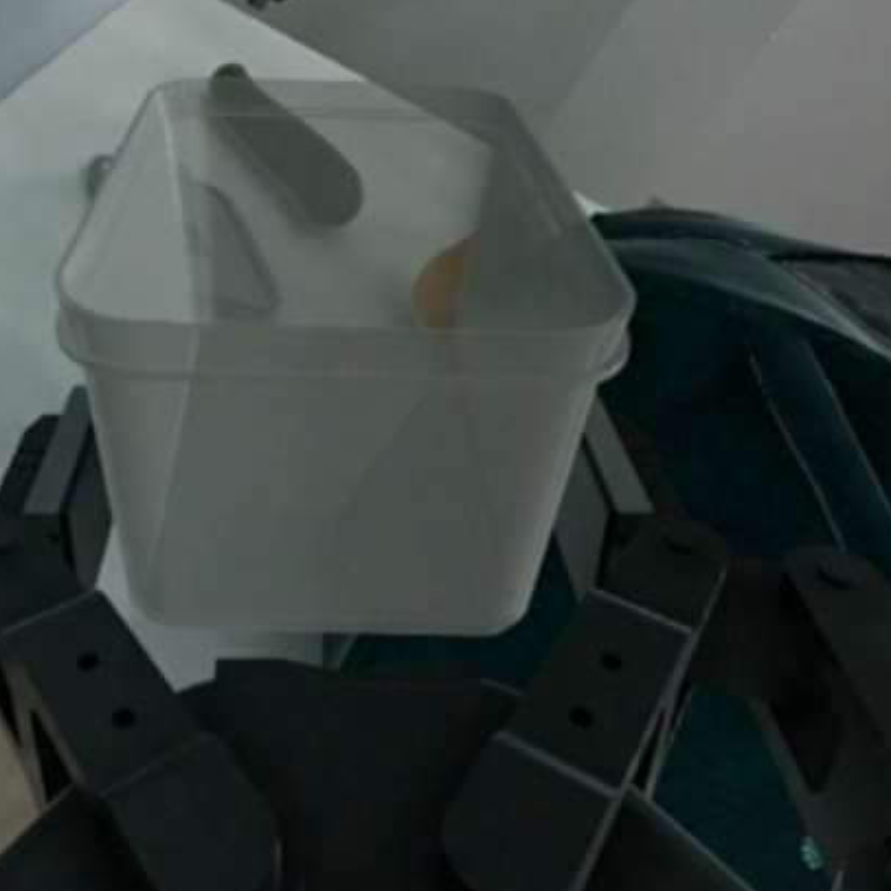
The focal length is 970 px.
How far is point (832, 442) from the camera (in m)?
0.231
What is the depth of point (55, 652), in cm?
10.8
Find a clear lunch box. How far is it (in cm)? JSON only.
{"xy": [398, 323], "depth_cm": 25.4}
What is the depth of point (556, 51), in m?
1.965
